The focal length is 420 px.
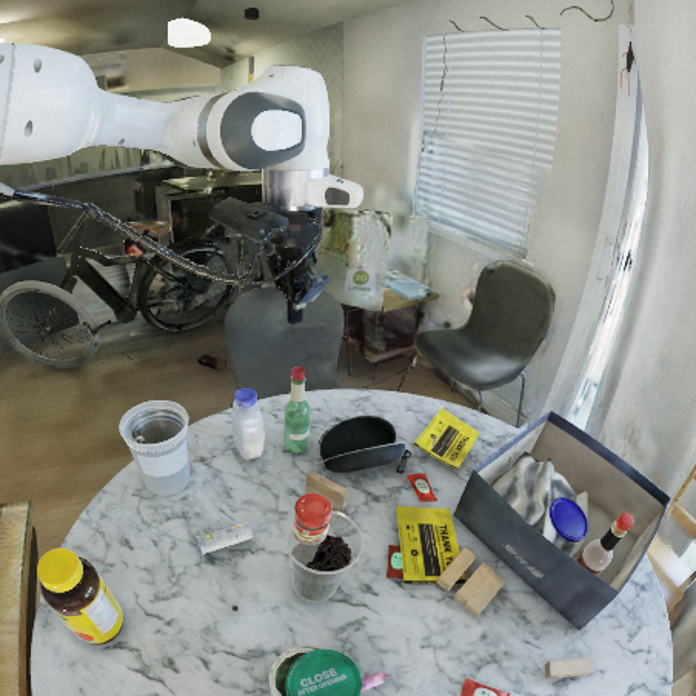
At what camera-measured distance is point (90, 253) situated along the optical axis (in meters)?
1.866

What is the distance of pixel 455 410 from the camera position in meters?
0.957

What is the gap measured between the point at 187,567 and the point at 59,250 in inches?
63.73

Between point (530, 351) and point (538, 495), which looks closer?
point (538, 495)

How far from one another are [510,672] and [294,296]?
2.040 ft

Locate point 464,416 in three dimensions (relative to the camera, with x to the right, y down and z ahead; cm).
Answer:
(26.8, 15.2, 93.9)

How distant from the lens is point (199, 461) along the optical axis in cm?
74.1

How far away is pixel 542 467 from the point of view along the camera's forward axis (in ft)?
2.243

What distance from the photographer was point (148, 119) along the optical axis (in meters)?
0.400

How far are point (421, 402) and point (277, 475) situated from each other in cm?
39.1

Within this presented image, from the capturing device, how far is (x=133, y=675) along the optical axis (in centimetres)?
37.6

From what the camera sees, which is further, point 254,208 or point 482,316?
point 482,316

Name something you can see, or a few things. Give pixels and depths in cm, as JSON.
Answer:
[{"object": "chair", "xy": [501, 307], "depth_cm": 189.6}, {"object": "translucent container", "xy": [167, 478], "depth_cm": 63.1}, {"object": "bicycle", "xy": [142, 273], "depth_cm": 219.8}, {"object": "green bottle", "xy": [296, 433], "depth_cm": 76.2}]

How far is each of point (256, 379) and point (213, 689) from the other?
1129 mm

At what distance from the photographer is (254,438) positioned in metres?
0.729

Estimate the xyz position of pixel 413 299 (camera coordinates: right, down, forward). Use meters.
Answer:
(0.347, -0.253, 2.211)

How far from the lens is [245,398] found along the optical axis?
0.706m

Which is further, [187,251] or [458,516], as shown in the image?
[187,251]
